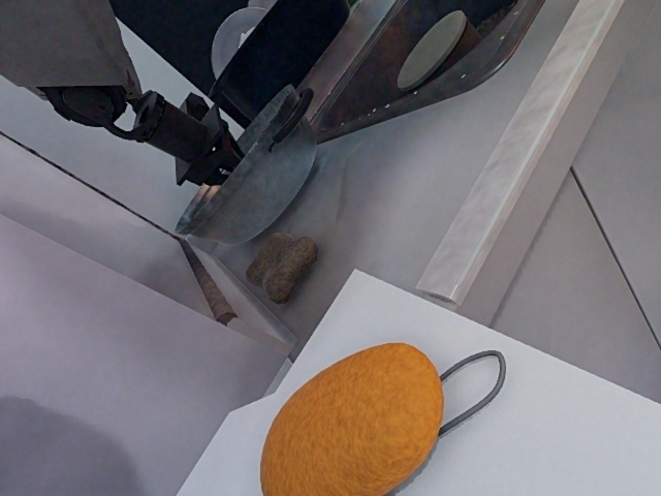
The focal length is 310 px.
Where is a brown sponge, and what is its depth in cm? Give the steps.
Position in the image: (271, 274)
Endpoints: (264, 289), (299, 237)
Size in pixels = sqrt((299 - 264)^2 + (289 - 237)^2) = 63 px
Actual size: about 5.8 cm
Distance from the camera = focal length * actual size / size in pixels = 310 * 5.8 / 63 = 28.5 cm
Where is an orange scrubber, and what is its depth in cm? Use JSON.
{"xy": [391, 394], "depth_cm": 10.3}
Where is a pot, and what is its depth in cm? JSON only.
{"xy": [228, 218], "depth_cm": 38.4}
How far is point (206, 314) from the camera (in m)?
0.202
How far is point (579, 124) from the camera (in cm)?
18.7
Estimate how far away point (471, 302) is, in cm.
15.9
